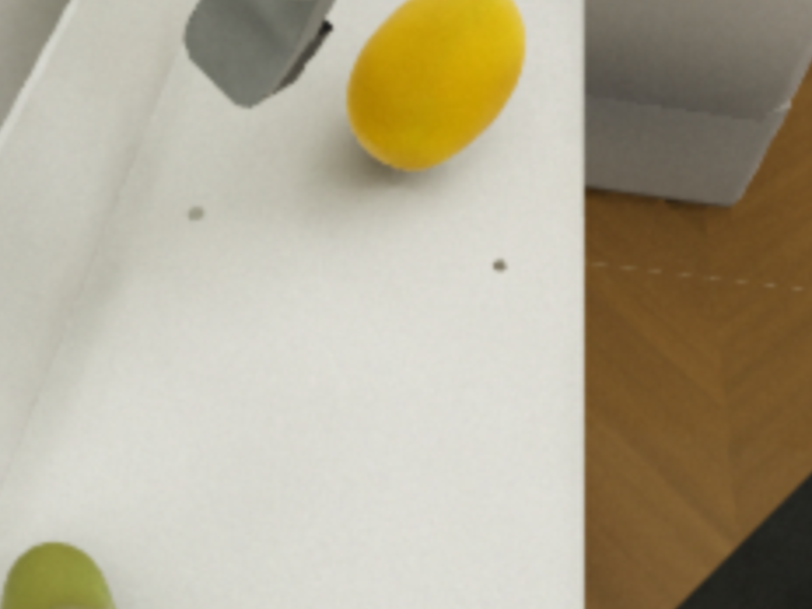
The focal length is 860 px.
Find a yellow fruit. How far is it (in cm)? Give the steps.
Position in the image: (425, 75)
Opposite edges: (385, 19), (489, 124)
Apparent size = √((489 − 385)² + (124 − 19)²) = 148 px
True size ≈ 5.8 cm
Distance = focal length × true size / apparent size = 860 × 5.8 / 148 = 33.7 cm
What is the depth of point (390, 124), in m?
0.331
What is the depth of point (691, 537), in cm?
148.4
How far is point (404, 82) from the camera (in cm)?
32.8
